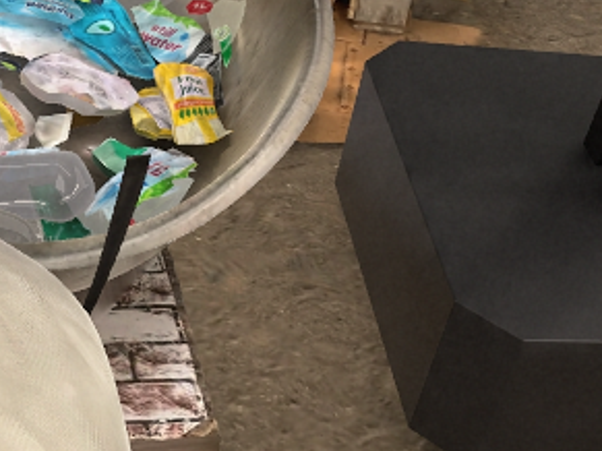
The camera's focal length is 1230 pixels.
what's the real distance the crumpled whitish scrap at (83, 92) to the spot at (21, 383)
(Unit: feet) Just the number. 1.7
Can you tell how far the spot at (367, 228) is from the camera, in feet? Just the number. 5.4
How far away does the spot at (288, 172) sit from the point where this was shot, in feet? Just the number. 6.2
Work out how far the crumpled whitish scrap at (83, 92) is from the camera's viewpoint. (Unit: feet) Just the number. 3.1
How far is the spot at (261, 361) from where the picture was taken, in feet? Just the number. 5.1
